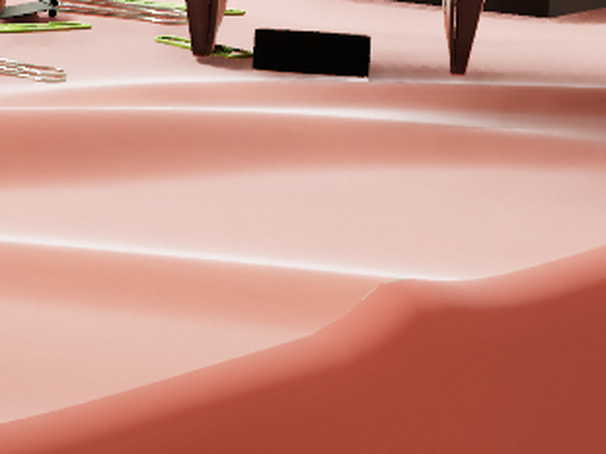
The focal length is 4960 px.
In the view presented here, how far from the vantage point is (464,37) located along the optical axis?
1055 millimetres

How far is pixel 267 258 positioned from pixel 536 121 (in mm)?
194

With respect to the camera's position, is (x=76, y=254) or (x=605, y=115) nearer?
(x=76, y=254)

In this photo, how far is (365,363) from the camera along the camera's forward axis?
74.6 centimetres

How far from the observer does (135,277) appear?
2.523 ft

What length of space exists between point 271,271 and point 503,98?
25.1cm

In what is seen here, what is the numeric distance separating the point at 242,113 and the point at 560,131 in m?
0.07

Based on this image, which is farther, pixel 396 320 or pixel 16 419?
pixel 396 320

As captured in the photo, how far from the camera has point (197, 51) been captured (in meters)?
1.06

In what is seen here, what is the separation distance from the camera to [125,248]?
0.80m

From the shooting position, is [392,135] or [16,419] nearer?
[16,419]

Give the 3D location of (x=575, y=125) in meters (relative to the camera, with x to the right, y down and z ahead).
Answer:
(0.054, -0.020, 0.990)

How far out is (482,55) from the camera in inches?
43.39

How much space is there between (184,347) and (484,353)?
70 mm

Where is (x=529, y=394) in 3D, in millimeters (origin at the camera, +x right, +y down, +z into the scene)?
(36, 27, 797)

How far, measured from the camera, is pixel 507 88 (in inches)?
40.27

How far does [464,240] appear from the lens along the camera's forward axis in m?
0.84
